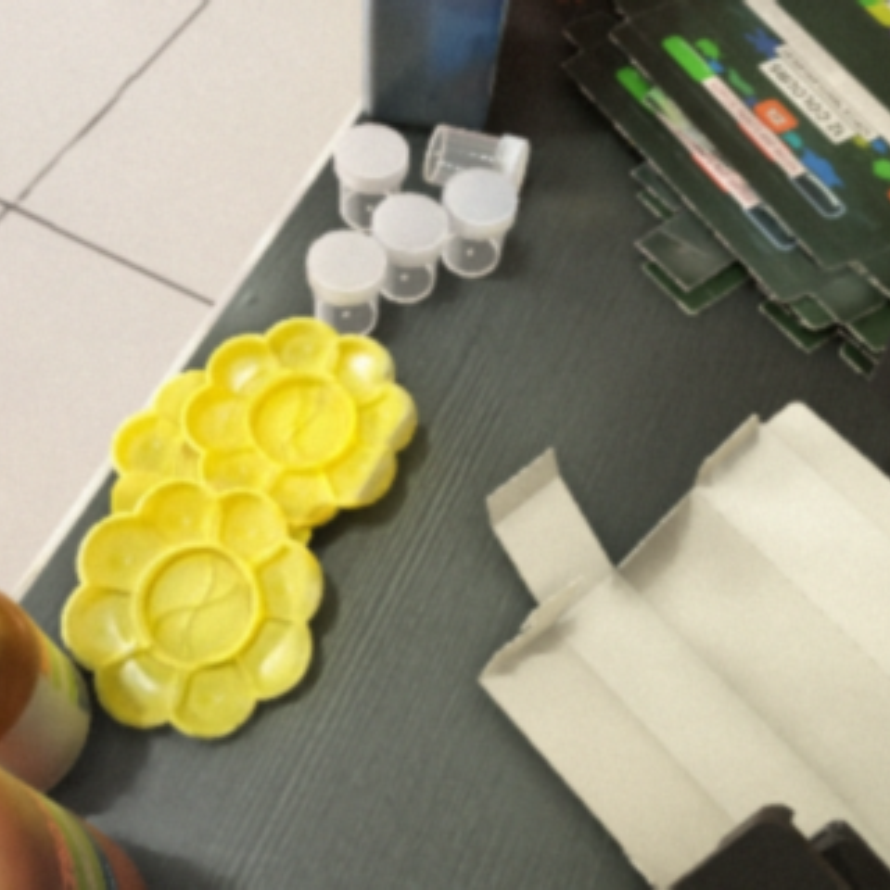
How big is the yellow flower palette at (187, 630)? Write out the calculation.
Real size ≈ 7.6 cm
Opposite edges: (171, 722), (212, 489)
Size in the image = √((212 − 171)² + (722 − 489)²) = 237 px
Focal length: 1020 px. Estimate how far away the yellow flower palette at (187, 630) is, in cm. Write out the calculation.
Depth = focal length × real size / size in the image = 1020 × 7.6 / 237 = 32.7 cm
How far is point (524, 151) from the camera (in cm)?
42.5
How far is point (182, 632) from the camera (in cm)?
33.7
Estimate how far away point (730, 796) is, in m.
0.327
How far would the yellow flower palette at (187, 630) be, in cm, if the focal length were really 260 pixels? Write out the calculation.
Depth = focal length × real size / size in the image = 260 × 7.6 / 237 = 8.3 cm
